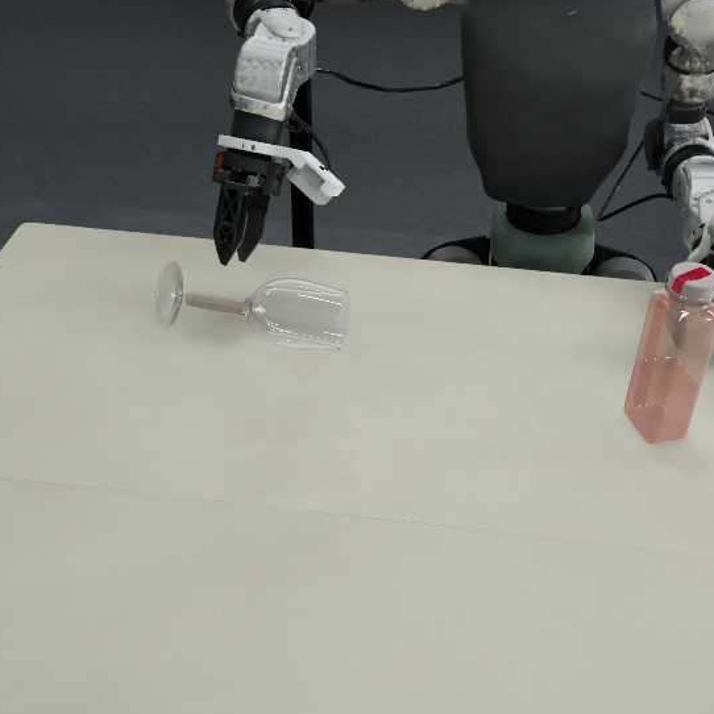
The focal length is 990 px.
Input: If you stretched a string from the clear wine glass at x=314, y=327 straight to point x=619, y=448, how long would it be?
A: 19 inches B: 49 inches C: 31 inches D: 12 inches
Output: D
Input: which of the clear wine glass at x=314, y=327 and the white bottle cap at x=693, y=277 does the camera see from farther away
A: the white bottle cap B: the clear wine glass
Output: B
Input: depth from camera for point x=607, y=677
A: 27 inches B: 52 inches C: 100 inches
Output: A
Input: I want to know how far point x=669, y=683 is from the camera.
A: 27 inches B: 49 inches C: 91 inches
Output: A
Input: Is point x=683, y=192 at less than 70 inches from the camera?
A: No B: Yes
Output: B
